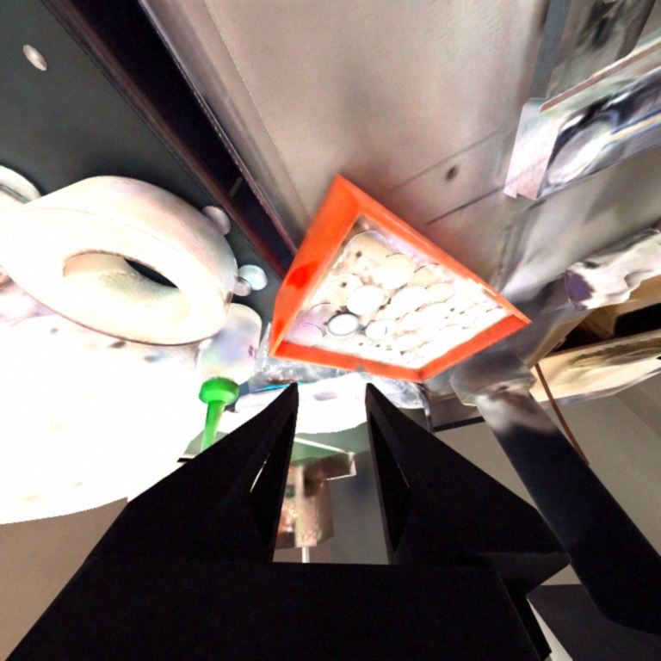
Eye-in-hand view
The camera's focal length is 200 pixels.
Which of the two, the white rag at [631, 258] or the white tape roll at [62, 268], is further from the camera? the white rag
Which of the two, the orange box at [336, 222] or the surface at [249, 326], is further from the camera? the surface at [249, 326]
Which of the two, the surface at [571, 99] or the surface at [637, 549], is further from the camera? the surface at [637, 549]
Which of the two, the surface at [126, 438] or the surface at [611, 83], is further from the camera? the surface at [126, 438]
